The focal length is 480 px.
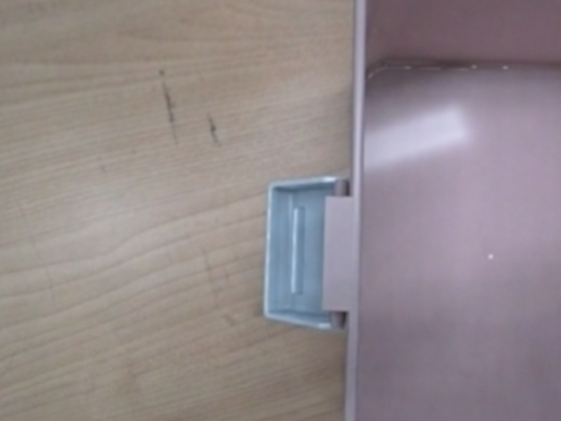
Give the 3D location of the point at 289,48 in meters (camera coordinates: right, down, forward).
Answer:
(0.006, -0.089, 0.267)

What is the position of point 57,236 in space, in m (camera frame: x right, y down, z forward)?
(-0.119, 0.015, 0.274)

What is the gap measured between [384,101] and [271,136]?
0.064 m

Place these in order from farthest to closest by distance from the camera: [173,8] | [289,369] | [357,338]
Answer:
[173,8]
[289,369]
[357,338]

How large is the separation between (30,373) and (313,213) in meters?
0.200

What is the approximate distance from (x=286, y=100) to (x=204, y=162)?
5.6cm

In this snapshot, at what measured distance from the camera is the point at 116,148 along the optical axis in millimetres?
274

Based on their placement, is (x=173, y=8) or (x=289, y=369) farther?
(x=173, y=8)

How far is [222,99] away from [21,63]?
0.371ft

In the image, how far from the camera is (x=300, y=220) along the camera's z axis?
6.28 inches

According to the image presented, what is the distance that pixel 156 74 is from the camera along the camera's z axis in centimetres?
27.4

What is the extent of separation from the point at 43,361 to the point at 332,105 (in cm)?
20.6

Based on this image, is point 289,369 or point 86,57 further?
point 86,57

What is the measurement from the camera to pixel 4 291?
0.902 feet

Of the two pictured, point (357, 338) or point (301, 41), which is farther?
point (301, 41)

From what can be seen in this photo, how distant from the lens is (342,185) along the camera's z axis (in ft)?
0.465

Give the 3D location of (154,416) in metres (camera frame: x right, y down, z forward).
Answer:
(-0.066, 0.109, 0.262)

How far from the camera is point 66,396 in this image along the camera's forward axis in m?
0.267

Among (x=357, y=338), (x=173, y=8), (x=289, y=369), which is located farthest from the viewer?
(x=173, y=8)

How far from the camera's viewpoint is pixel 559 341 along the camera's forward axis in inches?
9.35

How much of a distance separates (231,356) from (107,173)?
120 mm

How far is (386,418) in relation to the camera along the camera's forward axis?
24.4 centimetres

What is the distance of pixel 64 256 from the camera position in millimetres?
273
